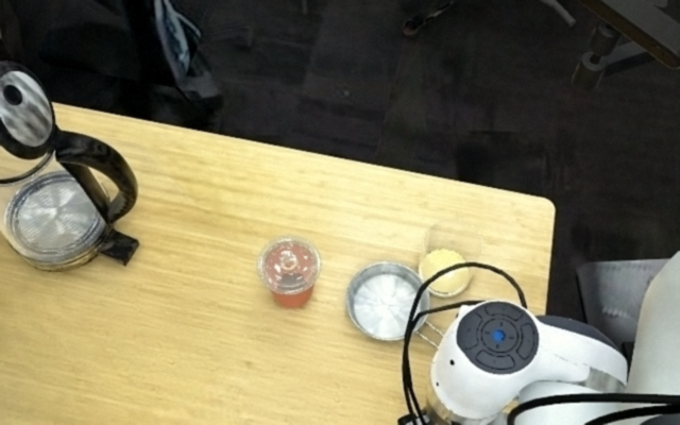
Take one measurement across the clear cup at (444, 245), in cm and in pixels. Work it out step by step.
Actual size: about 8.9 cm
Edge pixels: (420, 254), (480, 233)
Size in the image = sqrt((480 - 420)^2 + (254 - 233)^2) = 64 px
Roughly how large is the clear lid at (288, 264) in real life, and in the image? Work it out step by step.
Actual size: about 9.0 cm
Edge pixels: (256, 264), (321, 264)
Size in the image = 321 - 256 = 65 px
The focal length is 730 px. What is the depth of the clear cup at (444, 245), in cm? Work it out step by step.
Depth = focal length * actual size / size in the image = 730 * 8.9 / 64 = 101.5 cm
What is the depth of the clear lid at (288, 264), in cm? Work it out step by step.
Depth = focal length * actual size / size in the image = 730 * 9.0 / 65 = 101.1 cm
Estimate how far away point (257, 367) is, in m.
1.021
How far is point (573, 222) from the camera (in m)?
1.977
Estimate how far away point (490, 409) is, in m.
0.719
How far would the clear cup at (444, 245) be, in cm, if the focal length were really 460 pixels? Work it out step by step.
Depth = focal length * actual size / size in the image = 460 * 8.9 / 64 = 64.0 cm
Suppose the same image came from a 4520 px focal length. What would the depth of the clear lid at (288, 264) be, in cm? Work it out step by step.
Depth = focal length * actual size / size in the image = 4520 * 9.0 / 65 = 625.8 cm
